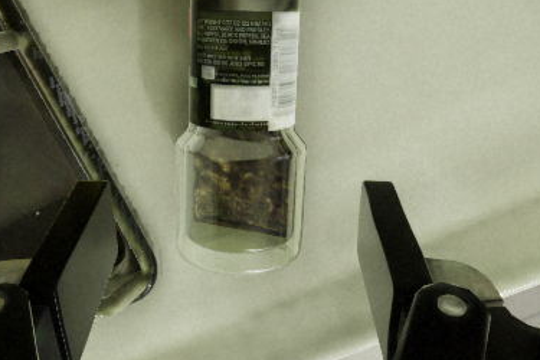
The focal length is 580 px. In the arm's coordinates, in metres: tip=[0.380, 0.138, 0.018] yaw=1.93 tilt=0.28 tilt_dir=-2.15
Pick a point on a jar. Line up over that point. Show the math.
Jar: pixel (241, 98)
Where the gripper would land: (254, 173)
Gap right in the picture ≈ -0.004 m
Gap up in the picture ≈ 0.022 m
Picture right, in the arm's axes = (cos(yaw), sin(yaw)) = (cos(1.93), sin(1.93)) = (-0.352, 0.936)
Picture up, in the arm's axes = (-sin(yaw), cos(yaw)) = (-0.936, -0.352)
Move = gap right · picture right + gap up · picture up = -0.004 · (-0.352, 0.936) + 0.022 · (-0.936, -0.352) = (-0.019, -0.011) m
Target = tip + move = (0.380, 0.138) + (-0.019, -0.011) = (0.361, 0.127) m
Distance to move = √((-0.019)² + (-0.011)²) = 0.022 m
Lined up before the move (within 0.02 m)? 0.022 ≥ 0.02, so no
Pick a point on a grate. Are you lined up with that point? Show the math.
Grate: pixel (16, 35)
Where the gripper would land: (254, 173)
Gap right in the picture ≈ -0.093 m
Gap up in the picture ≈ 0.037 m
Picture right, in the arm's axes = (cos(yaw), sin(yaw)) = (cos(1.93), sin(1.93)) = (-0.352, 0.936)
Picture up, in the arm's axes = (-sin(yaw), cos(yaw)) = (-0.936, -0.352)
Move = gap right · picture right + gap up · picture up = -0.093 · (-0.352, 0.936) + 0.037 · (-0.936, -0.352) = (-0.002, -0.100) m
Target = tip + move = (0.380, 0.138) + (-0.002, -0.100) = (0.378, 0.038) m
Distance to move = √((-0.002)² + (-0.100)²) = 0.100 m
Lined up (within 0.02 m)? 0.100 ≥ 0.02, so no
